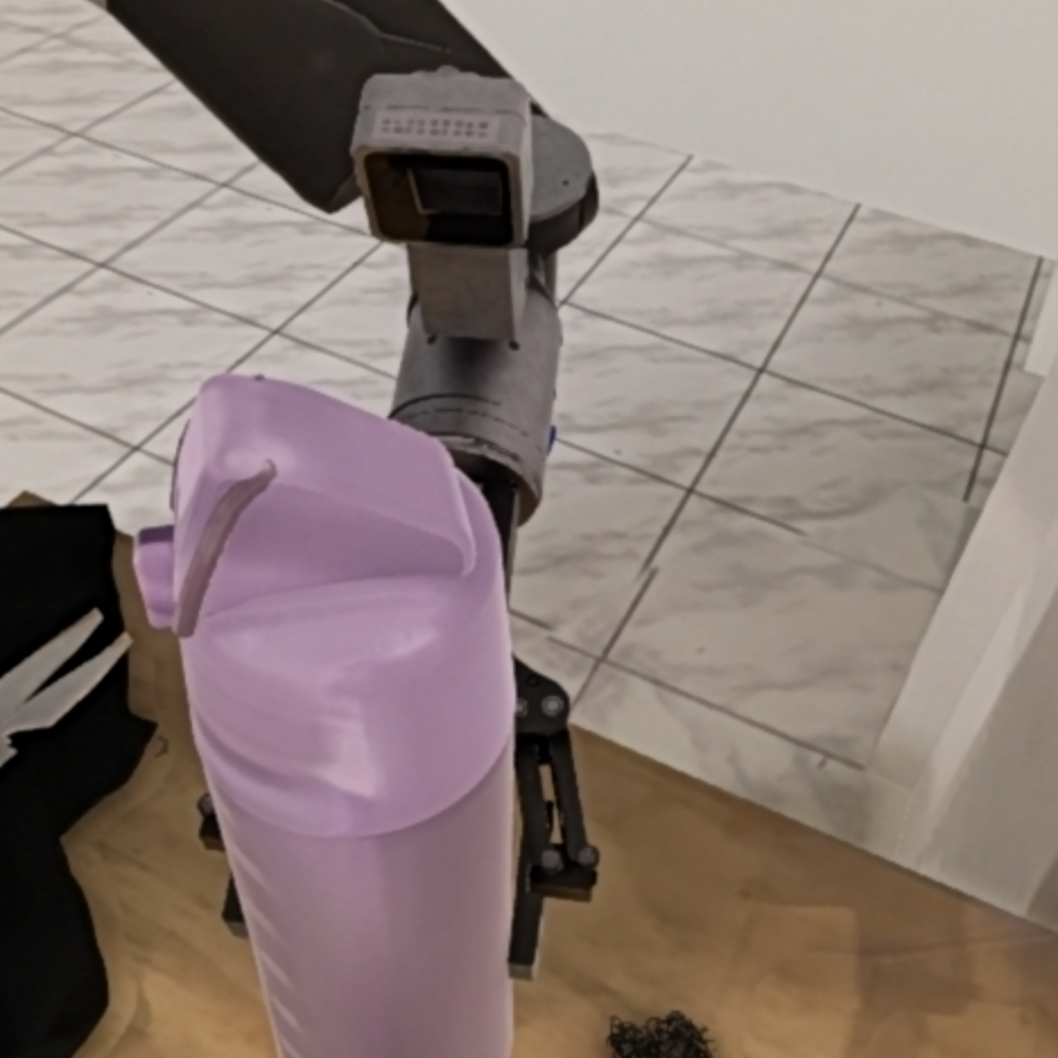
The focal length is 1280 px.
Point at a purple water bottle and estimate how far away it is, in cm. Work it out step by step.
Position in the image: (396, 1013)
Edge pixels: (257, 967), (510, 932)
Size in pixels = sqrt((510 - 257)^2 + (967 - 932)^2) = 255 px
Physical size: about 6.4 cm
Distance from the camera = focal length * physical size / size in pixels = 1280 * 6.4 / 255 = 32.1 cm
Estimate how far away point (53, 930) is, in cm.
43.6
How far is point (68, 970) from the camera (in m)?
0.427
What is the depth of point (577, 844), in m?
0.353
